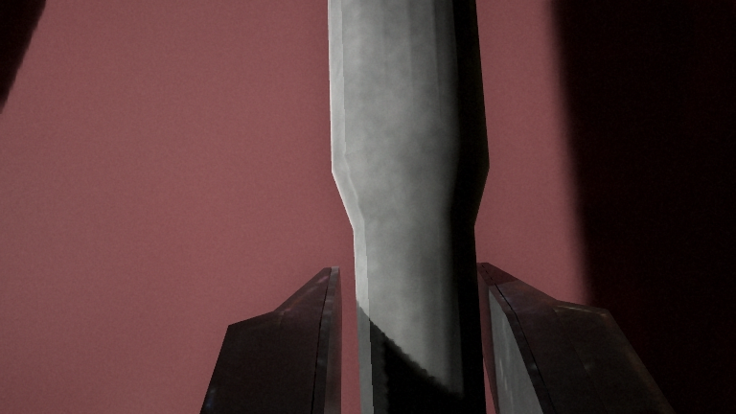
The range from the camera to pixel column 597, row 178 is 166 millimetres.
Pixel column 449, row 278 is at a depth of 113 millimetres.
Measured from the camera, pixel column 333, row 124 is 125 millimetres away.
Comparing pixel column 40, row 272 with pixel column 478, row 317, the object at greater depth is pixel column 40, row 272.
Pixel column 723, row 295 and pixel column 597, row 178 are 32 millimetres apart.
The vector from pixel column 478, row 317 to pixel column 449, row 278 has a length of 8 millimetres.
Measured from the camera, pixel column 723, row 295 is 159 millimetres away.
